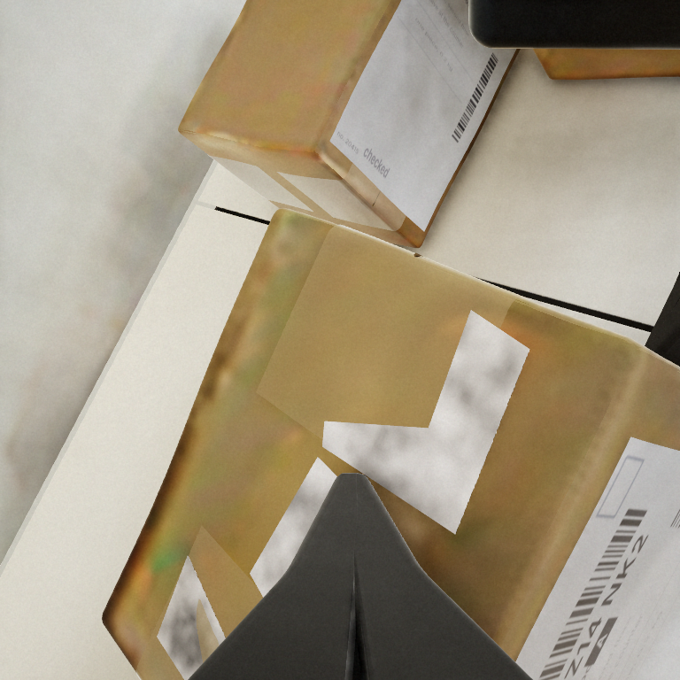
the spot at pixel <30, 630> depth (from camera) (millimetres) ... 404
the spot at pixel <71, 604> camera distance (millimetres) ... 391
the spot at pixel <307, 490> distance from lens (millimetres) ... 123
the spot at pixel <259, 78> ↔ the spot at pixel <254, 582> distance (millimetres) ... 243
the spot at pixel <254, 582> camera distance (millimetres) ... 128
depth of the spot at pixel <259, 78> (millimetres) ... 309
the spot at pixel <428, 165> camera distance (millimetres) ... 317
